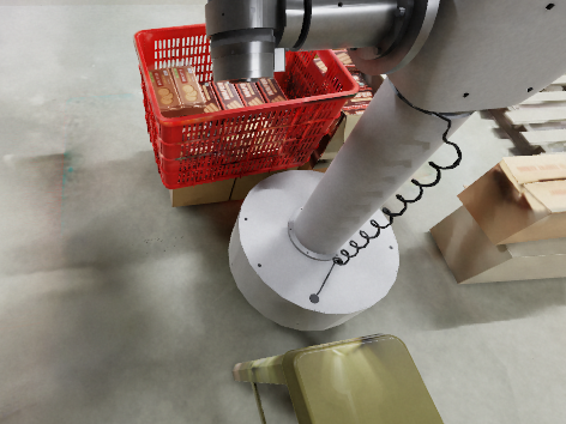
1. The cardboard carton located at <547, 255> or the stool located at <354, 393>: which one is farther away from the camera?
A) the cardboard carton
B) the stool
A
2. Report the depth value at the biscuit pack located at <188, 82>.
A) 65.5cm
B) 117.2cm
B
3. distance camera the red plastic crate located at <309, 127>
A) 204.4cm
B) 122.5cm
B
